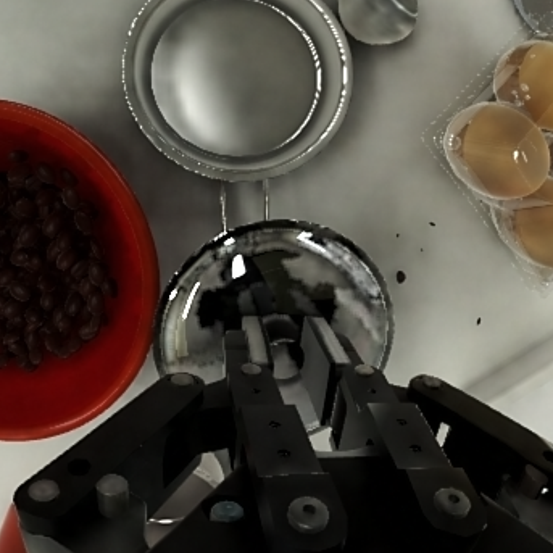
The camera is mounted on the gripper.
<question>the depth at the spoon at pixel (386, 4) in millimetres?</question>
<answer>217 millimetres</answer>
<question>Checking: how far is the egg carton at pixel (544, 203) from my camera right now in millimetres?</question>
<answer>194 millimetres</answer>
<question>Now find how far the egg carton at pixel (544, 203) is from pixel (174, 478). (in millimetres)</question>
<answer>190 millimetres</answer>
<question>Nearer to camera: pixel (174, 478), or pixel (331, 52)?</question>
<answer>pixel (174, 478)</answer>
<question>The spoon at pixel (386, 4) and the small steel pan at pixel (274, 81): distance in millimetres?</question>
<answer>74 millimetres</answer>
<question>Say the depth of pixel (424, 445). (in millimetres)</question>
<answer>91 millimetres</answer>
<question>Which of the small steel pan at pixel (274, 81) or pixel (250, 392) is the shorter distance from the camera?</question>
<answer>pixel (250, 392)</answer>
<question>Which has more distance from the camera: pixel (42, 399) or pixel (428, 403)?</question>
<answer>pixel (42, 399)</answer>
